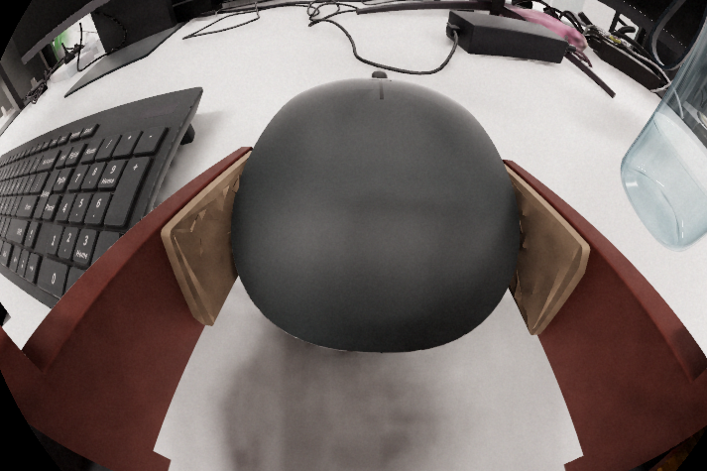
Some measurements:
| tool-frame planar end effector move to the clear water bottle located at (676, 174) (mm) | 164 right; 10 up |
| tip-to-loose black cables located at (412, 71) offset (mm) | 28 right; 31 up; 145 forward |
| in-plane offset from the gripper's centerline to the black power adapter located at (485, 30) (mm) | 102 right; 78 up |
